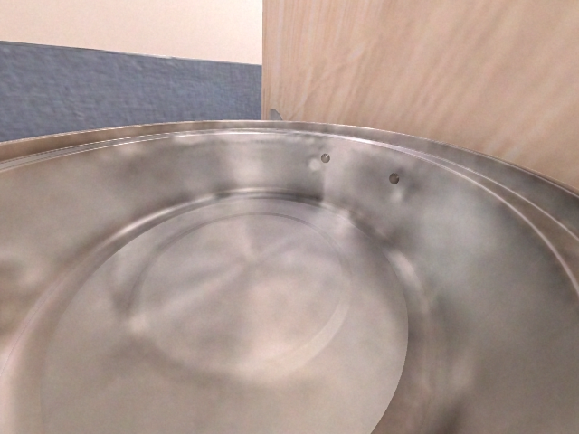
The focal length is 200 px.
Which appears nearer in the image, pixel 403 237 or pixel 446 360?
pixel 446 360

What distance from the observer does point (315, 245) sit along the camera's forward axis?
0.063 meters

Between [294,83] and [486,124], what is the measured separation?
12.9 cm

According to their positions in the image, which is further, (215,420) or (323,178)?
(323,178)

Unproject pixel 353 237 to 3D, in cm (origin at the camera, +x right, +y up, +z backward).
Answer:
(2.1, -0.7, -6.7)

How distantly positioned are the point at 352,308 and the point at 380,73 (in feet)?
0.380

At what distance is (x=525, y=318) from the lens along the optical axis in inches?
0.84

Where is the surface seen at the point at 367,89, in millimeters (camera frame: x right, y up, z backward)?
(43, 71, -111)

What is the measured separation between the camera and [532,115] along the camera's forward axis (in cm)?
6.7

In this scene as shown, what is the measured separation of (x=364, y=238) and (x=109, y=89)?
9.50 inches

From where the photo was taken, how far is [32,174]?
0.146 feet

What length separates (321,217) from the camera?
78 millimetres

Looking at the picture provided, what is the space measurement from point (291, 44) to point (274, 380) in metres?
0.194

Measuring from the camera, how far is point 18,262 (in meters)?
0.041

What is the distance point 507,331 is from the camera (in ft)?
0.076

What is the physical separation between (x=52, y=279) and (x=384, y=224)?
9.1 cm

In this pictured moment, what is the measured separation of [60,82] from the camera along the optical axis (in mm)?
158

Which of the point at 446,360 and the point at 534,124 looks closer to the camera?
the point at 446,360

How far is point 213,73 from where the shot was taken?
0.680 feet

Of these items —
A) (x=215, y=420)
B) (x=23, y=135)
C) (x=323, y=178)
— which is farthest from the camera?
(x=23, y=135)

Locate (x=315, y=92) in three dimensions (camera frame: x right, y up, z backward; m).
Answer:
(0.018, 0.089, -0.143)

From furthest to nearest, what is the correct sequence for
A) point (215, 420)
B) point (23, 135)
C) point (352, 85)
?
point (23, 135) → point (352, 85) → point (215, 420)

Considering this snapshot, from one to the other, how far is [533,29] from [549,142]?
0.116 feet
